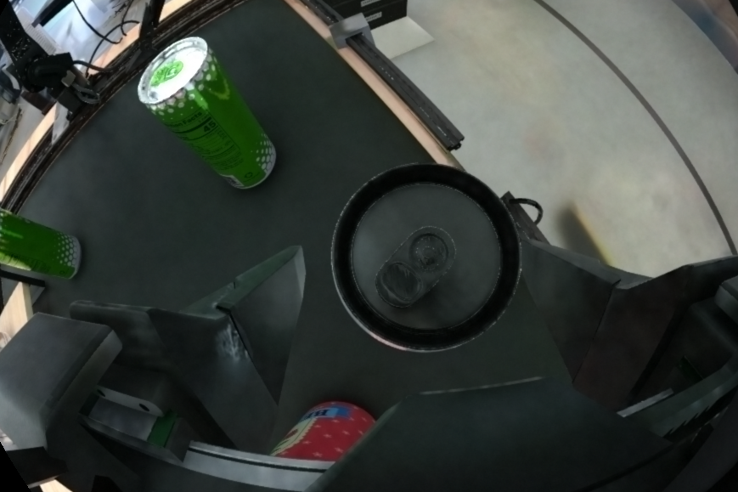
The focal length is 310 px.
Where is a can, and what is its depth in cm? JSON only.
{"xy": [459, 276], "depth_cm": 8.6}
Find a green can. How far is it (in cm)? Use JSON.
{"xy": [211, 132], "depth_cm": 16.7}
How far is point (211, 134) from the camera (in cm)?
16.8
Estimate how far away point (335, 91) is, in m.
0.282
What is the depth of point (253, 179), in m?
0.240
